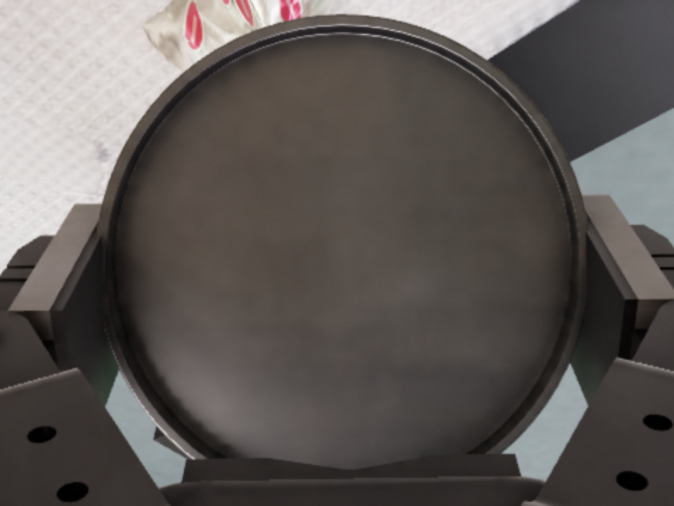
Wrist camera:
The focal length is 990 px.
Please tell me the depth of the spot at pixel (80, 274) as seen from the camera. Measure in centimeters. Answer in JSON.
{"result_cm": 12.7}
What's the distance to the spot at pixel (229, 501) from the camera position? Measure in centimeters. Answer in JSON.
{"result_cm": 8.6}
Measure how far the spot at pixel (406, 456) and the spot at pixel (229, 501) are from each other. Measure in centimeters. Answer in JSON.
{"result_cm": 5.8}
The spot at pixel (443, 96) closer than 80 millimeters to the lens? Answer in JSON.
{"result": false}
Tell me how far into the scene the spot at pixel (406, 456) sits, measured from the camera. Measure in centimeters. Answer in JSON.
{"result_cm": 14.1}
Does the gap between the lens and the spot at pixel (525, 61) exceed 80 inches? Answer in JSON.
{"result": false}
